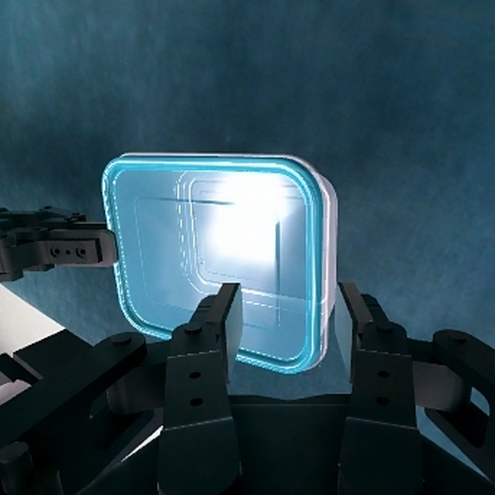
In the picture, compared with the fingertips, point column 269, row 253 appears higher.
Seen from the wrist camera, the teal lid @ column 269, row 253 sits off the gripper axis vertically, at 0.3 in up.
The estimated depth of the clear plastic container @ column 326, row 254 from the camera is 7.3 in.
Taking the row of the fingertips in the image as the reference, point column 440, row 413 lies below it.
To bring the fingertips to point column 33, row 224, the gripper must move 6.6 in left, 0.3 in up and 4.5 in forward.
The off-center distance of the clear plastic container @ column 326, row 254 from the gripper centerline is 0.7 in right.
